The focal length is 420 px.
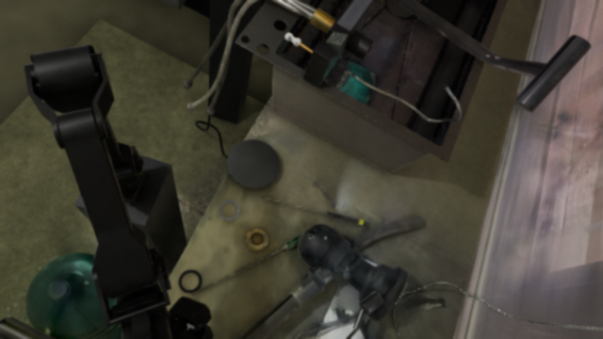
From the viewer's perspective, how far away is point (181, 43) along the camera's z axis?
2.149 metres

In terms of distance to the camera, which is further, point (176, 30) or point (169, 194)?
point (176, 30)

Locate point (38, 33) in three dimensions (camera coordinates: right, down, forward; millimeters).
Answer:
(-1255, -649, 2007)

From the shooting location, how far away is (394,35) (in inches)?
45.36

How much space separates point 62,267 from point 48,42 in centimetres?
122.9

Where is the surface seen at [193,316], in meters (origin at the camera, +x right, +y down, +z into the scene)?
(-0.167, 0.228, 0.653)

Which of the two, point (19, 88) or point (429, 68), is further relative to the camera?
point (19, 88)

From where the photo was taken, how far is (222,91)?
1809mm

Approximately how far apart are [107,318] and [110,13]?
2.030 metres

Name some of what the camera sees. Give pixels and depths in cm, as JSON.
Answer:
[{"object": "dark grey handle", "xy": [550, 80], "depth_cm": 65.8}, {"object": "brass locking nut", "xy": [249, 242], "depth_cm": 85.1}, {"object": "green handled screwdriver", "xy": [291, 243], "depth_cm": 86.4}, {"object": "round grey drain cover", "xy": [252, 165], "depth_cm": 90.9}]

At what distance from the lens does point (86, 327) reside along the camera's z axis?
1290 millimetres

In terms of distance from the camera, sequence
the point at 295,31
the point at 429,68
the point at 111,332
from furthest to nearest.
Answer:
the point at 111,332, the point at 429,68, the point at 295,31

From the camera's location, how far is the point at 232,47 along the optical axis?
152.9cm

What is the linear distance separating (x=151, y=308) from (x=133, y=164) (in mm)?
283

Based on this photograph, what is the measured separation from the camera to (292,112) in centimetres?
94.8

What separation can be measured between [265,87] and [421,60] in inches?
45.07

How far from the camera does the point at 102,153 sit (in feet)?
1.547

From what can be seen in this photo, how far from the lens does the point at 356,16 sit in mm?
754
